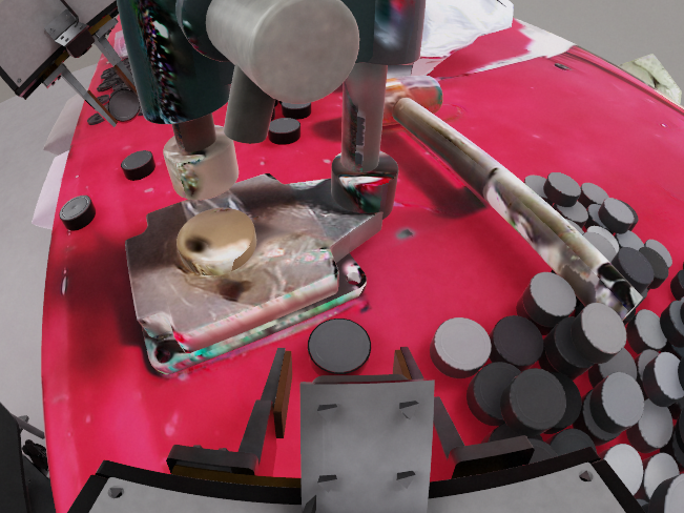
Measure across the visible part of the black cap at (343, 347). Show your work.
True span ≈ 3.4 cm
Opposite edges: (308, 347), (370, 347)
Span in pixels = 370 - 308 = 62 px
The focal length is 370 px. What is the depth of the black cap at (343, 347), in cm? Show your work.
Depth = focal length * true span / span in pixels = 370 * 3.4 / 62 = 20.3 cm
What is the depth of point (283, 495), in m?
0.072
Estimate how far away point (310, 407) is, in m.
0.067
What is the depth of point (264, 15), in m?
0.068
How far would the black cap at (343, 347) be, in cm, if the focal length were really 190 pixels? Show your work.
Depth = focal length * true span / span in pixels = 190 * 3.4 / 62 = 10.4 cm
